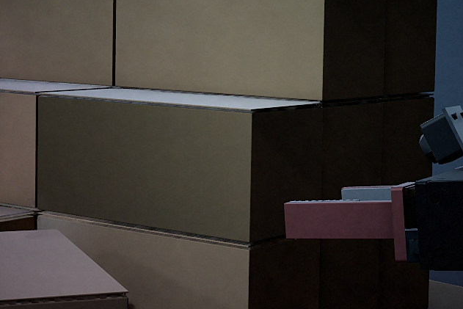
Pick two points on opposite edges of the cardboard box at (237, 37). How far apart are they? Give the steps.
True size ≈ 23.3 cm
Opposite edges: (116, 36), (384, 39)
Size in the image = √((384 − 116)² + (39 − 36)²) = 268 px
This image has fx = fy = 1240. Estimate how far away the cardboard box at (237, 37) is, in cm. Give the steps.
Depth = focal length × true size / size in the image = 1240 × 23.3 / 268 = 107.8 cm
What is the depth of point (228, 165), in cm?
88.5
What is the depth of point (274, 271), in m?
0.903
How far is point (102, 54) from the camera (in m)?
1.080
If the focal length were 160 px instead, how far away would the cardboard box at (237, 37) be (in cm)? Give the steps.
Depth = focal length × true size / size in the image = 160 × 23.3 / 268 = 13.9 cm
